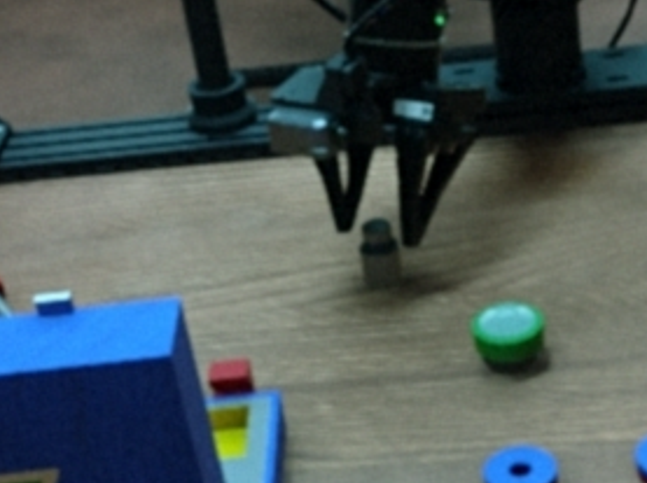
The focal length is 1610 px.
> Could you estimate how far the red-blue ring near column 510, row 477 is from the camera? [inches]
It's 32.1 inches away.
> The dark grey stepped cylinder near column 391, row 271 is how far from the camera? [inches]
The depth is 39.5 inches.
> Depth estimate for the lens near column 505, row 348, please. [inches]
35.3 inches, roughly.
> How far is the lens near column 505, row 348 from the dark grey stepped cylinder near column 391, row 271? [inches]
Roughly 5.1 inches in a straight line.
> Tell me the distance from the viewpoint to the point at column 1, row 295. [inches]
Roughly 41.7 inches.
